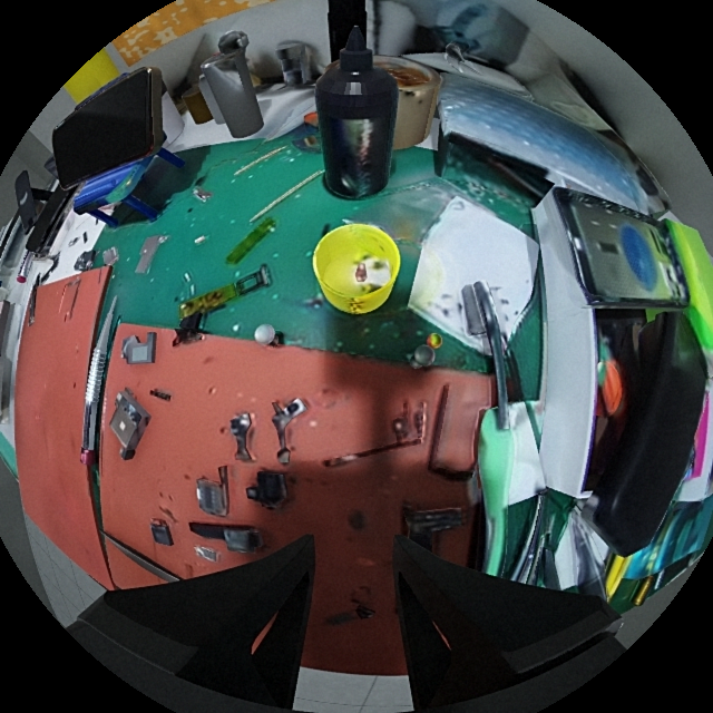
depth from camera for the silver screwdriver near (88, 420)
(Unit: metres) about 0.125 m
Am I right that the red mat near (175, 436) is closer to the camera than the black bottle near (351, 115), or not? no
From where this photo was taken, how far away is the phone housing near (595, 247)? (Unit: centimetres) about 10.3 cm
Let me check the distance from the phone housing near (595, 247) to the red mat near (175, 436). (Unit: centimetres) about 25.8 cm
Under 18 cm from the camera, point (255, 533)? yes
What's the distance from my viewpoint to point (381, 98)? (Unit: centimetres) about 8.6 cm
